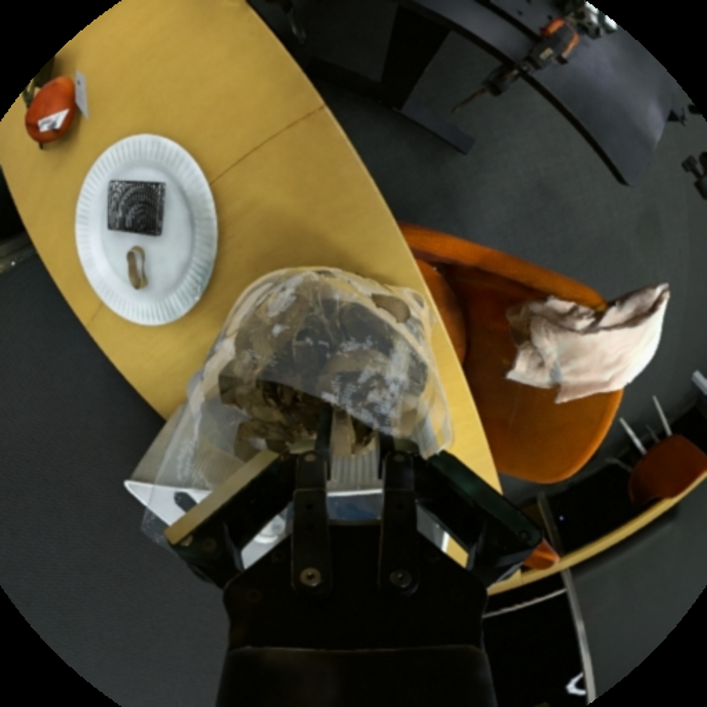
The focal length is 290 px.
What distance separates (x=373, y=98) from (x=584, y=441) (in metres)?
1.004

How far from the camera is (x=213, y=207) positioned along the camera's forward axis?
230 mm

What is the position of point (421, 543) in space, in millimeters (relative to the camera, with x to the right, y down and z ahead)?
(23, 64, 82)

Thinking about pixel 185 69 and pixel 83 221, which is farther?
pixel 83 221

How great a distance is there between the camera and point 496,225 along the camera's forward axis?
0.902m

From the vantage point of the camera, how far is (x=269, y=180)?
0.754 feet

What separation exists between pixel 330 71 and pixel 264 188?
2.452 feet

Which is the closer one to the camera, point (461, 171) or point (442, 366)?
point (442, 366)

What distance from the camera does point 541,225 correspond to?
880 millimetres

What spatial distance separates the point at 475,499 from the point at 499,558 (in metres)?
0.026

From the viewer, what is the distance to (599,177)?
72.3 centimetres

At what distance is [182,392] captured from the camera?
1.242 ft

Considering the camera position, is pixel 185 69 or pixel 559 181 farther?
pixel 559 181

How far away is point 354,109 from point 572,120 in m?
0.810

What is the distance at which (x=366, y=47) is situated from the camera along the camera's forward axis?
0.570 metres

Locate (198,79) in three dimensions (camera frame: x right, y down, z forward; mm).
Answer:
(-151, -267, 163)

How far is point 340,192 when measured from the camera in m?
0.237
